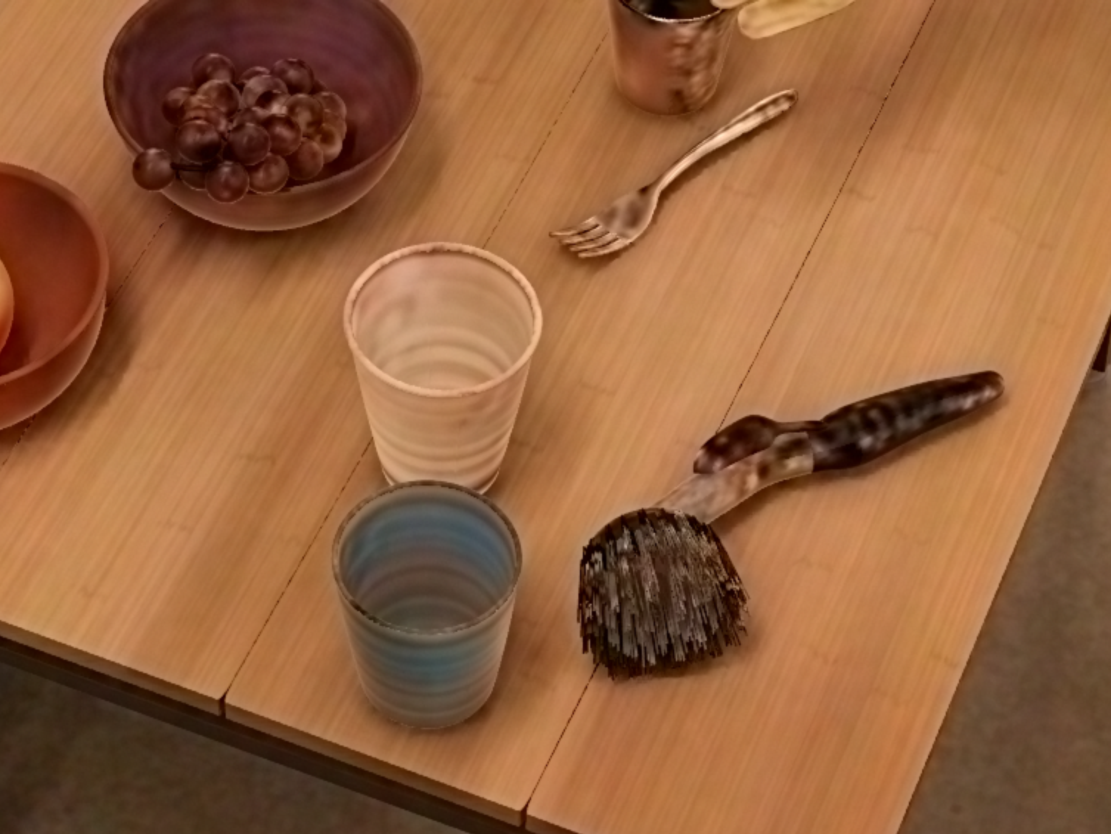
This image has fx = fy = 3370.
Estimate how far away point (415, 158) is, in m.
1.705
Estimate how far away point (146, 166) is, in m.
1.578
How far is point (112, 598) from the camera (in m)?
1.534
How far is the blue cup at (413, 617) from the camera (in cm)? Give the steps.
True size ≈ 10.9 cm
Opposite edges: (393, 719), (442, 481)
Apparent size = √((442 - 393)² + (719 - 481)²) = 243 px
Depth = focal length · true size / apparent size = 3370 · 10.9 / 243 = 151.2 cm
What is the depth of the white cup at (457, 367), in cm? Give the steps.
True size ≈ 7.8 cm
Opposite edges: (354, 357), (527, 374)
Apparent size = √((527 - 354)² + (374 - 357)²) = 174 px
Depth = focal length · true size / apparent size = 3370 · 7.8 / 174 = 151.1 cm
